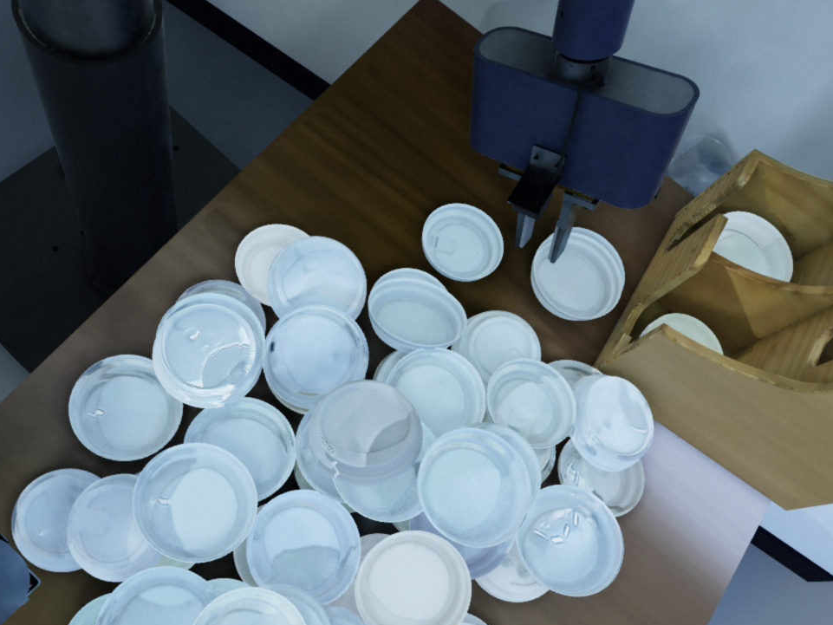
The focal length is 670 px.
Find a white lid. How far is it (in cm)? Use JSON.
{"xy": [584, 276], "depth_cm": 65.0}
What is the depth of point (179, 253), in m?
0.611
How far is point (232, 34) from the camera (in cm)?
190.8
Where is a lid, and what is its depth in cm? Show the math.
Position in the image: (414, 577)
Opposite edges: (354, 589), (471, 589)
Apparent size = 471 − 354 = 117 px
Physical size ≈ 9.0 cm
Depth = focal length × physical size ÷ apparent size = 670 × 9.0 ÷ 117 = 51.5 cm
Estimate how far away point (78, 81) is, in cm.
73.8
